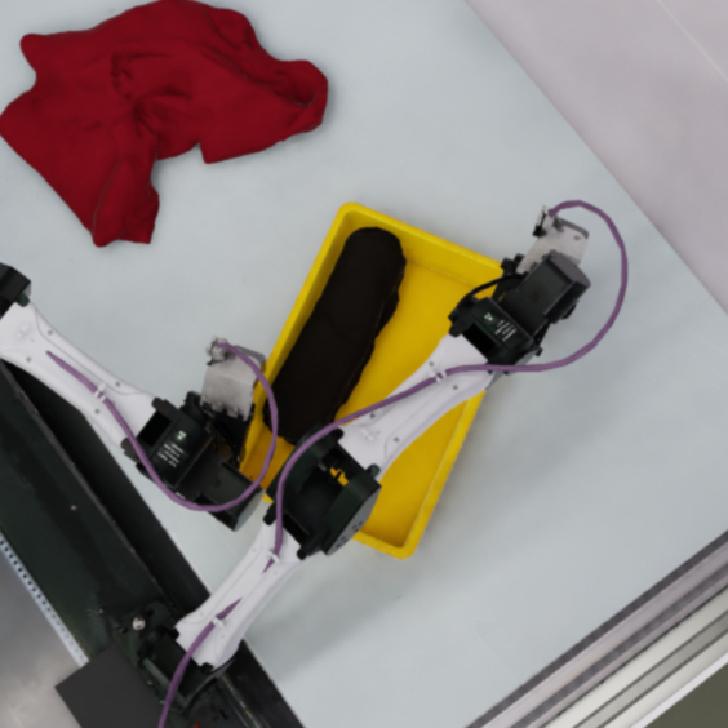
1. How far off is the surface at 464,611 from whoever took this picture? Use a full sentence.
The surface at 464,611 is at a depth of 1.97 m.
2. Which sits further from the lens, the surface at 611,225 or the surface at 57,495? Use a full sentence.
Between the surface at 57,495 and the surface at 611,225, the more distant from the lens is the surface at 57,495.
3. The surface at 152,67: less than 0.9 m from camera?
nope
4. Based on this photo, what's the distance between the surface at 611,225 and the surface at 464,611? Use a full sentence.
In the real scene, the surface at 611,225 and the surface at 464,611 are separated by 0.51 m, point to point.
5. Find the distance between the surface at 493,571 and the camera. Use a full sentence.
The estimated depth of the surface at 493,571 from the camera is 1.98 m.
